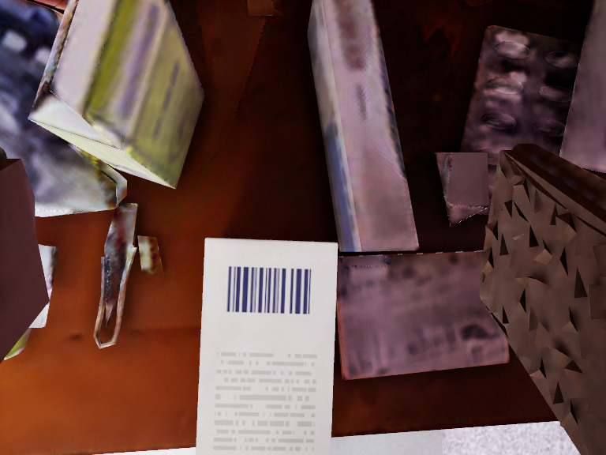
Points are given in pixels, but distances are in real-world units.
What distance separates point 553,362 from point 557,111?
23.3 cm

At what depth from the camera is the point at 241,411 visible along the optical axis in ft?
0.642

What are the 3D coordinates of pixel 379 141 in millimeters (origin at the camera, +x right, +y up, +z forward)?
(28, 31, 201)

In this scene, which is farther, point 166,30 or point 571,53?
point 571,53

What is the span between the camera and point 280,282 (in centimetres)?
19.8

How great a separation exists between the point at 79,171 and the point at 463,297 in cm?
17.8

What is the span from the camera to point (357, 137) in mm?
201

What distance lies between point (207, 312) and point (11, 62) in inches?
5.15

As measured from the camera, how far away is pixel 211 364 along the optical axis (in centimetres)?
19.6

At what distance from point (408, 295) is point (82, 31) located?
17.9cm

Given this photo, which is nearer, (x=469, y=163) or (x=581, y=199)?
(x=581, y=199)

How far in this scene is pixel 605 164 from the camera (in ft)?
0.805

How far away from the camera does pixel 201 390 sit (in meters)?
0.195

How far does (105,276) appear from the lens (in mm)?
246

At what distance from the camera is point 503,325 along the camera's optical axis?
0.081 m

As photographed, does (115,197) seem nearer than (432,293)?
Yes

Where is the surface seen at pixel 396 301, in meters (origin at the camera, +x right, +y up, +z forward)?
(0.043, -0.034, 0.256)

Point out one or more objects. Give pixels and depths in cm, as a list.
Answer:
- yellow-green carton [136, 125]: 16.5 cm
- small metal clipper [121, 247]: 25.0 cm
